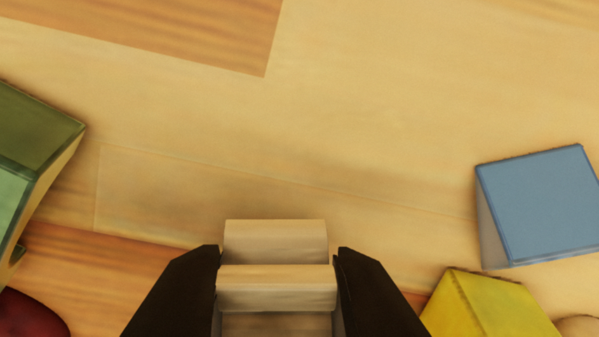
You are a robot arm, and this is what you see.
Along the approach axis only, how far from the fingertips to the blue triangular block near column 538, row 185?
~0.022 meters
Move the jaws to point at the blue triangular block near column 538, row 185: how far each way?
Right: 0.071 meters, up: 0.013 meters
